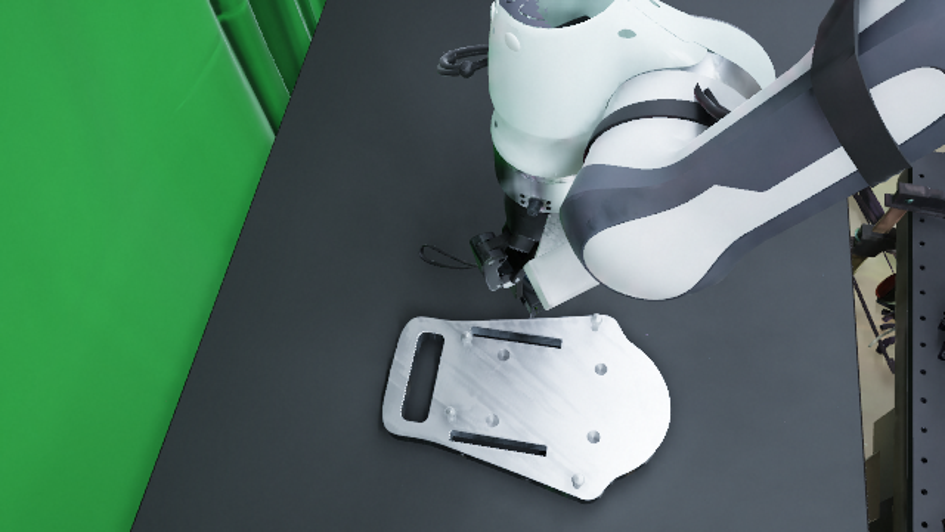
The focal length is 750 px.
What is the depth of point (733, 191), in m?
0.36
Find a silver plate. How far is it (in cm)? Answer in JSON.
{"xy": [578, 421], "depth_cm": 73.2}
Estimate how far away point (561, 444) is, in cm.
72.3
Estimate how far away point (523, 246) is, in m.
0.64
